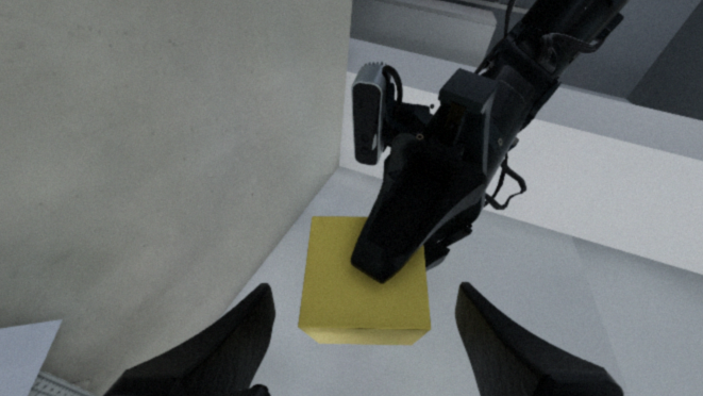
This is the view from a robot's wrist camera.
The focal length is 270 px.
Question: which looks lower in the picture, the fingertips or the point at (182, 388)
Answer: the point at (182, 388)

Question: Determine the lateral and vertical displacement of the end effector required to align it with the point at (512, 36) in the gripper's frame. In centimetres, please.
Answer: 11.9 to the right, then 14.1 up

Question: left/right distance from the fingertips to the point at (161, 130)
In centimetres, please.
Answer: 25.0 to the left

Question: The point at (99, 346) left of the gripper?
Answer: yes

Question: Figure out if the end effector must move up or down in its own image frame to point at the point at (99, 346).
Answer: down

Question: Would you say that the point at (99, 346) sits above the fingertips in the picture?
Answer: no

